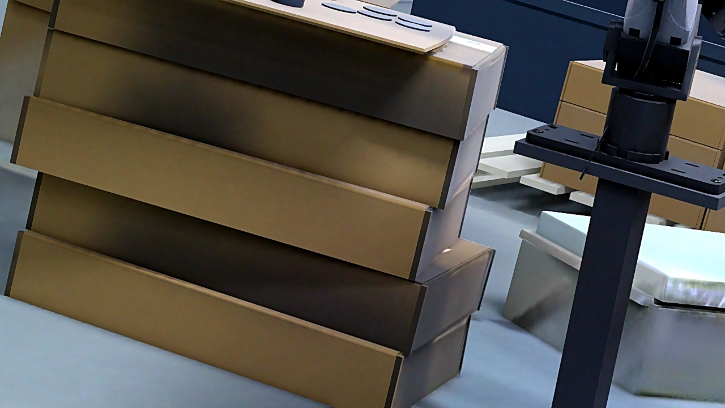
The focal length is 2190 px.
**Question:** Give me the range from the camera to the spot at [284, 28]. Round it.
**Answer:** About 2.4 m

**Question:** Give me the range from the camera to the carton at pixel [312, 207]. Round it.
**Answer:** About 2.4 m

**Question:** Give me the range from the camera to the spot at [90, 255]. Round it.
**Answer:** About 2.5 m

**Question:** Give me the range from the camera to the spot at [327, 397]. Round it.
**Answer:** About 2.4 m

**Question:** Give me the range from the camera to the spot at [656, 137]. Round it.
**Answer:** About 2.1 m

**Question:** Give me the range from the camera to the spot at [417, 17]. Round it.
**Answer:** About 2.5 m

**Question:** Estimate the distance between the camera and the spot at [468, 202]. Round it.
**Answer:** About 3.8 m

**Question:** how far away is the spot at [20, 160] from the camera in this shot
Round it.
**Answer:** About 2.4 m

